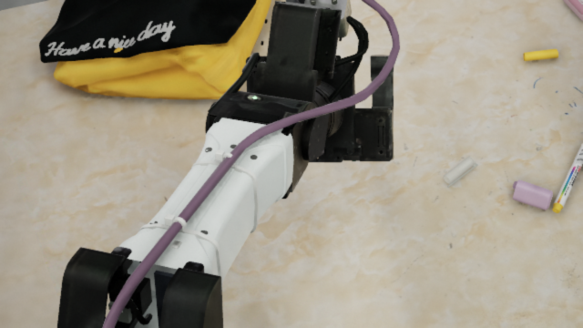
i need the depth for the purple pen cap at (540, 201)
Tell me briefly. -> About 42.1 in.
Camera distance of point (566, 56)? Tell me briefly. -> 47.6 in, roughly.
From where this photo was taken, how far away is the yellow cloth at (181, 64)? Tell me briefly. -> Roughly 46.8 in from the viewpoint.
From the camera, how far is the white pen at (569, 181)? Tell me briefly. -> Looks like 42.7 in.
